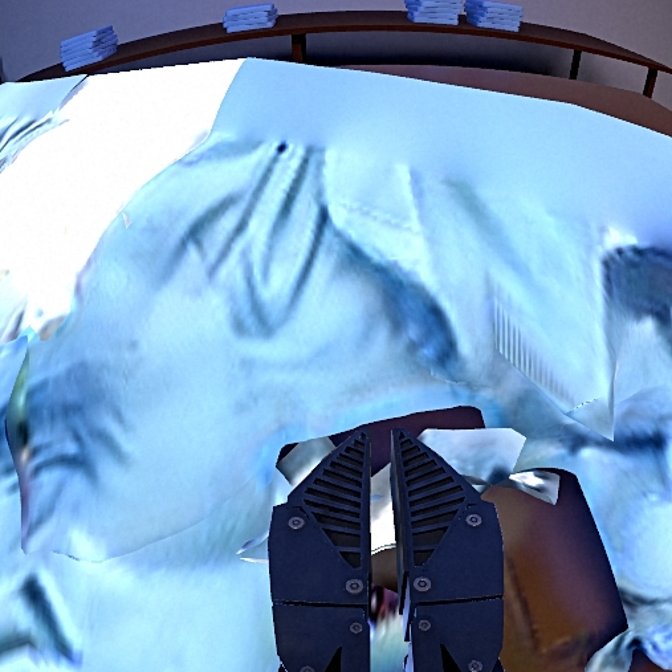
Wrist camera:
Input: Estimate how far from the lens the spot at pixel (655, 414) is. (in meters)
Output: 0.161 meters
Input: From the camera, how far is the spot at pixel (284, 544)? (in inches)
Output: 4.3 inches
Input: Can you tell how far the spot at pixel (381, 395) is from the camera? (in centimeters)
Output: 23.7 centimeters
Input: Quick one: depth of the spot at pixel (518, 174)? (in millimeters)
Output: 201 millimeters
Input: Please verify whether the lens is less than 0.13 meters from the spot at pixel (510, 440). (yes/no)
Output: no
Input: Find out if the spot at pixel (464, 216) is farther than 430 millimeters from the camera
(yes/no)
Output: no
